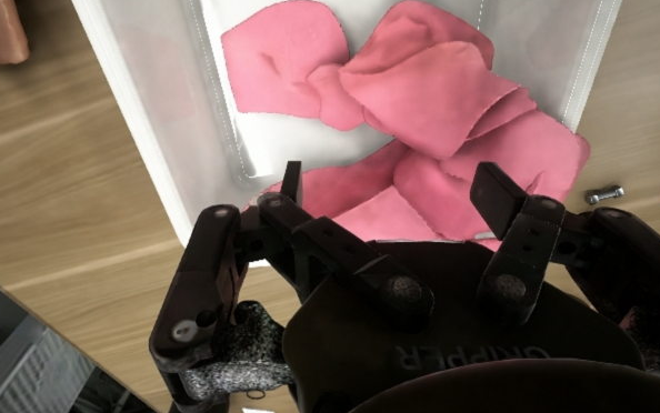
How far from the camera would you say the spot at (542, 155) is?
A. 0.198 m
B. 0.394 m
A
Does the camera see the spot at (387, 292) at a greater distance than the spot at (518, 17)?
A. No
B. Yes
A
Out of the spot at (303, 264) and the spot at (482, 286), which one is the farther away?
A. the spot at (482, 286)
B. the spot at (303, 264)
B
The spot at (467, 312) — depth?
A. 0.049 m
B. 0.080 m
B
What distance is the spot at (351, 353) from the camera at?
A. 0.033 m
B. 0.069 m
B
